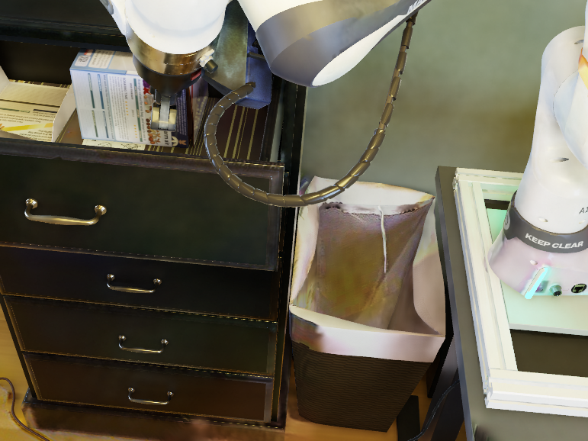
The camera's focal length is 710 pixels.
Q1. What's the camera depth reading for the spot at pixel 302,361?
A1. 1.70 metres from the camera.

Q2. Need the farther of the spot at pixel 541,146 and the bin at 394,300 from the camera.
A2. The bin at 394,300, it's more distant.

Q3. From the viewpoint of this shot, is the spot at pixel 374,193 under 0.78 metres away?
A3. No.

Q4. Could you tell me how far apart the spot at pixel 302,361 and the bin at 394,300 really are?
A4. I get 0.47 metres.

